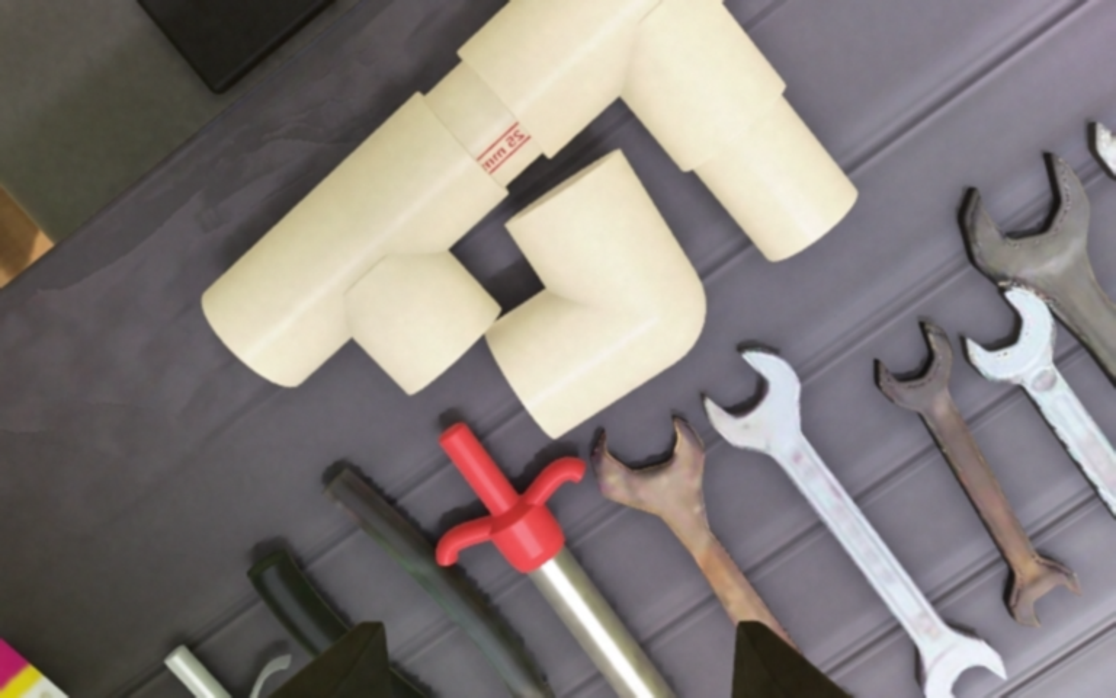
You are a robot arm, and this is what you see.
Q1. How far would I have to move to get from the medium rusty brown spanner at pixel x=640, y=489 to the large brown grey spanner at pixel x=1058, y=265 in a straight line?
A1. 14.7 centimetres

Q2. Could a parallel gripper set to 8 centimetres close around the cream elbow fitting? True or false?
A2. true

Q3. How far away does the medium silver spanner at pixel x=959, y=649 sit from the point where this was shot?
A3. 30.3 centimetres

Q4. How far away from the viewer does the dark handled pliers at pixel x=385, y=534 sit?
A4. 28.0 centimetres

